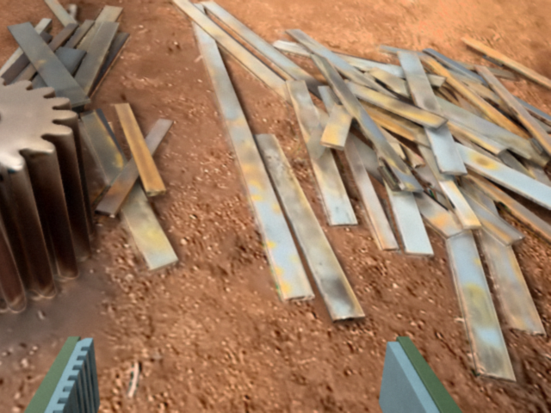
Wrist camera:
Q1. Estimate the left/right move needed to align the gripper with the grey flat bar located at (314, 243).
A1. Right: 95 mm.

Q2. Is the surface at (532, 406) right of the gripper or left of it?
A2. Right.

Q3. How far ahead, along the approach direction, is the surface at (532, 406) from the gripper fingers?
A3. 189 mm.

Q4. How far away along the pointing direction is the grey flat bar located at (314, 243) from the gripper fingertips?
A4. 341 mm.

Q5. can u tell if the surface at (504, 366) is left or right of gripper
A5. Right.

Q6. what sideways move puts the gripper in line with the surface at (210, 227)?
A6. Left: 16 mm.

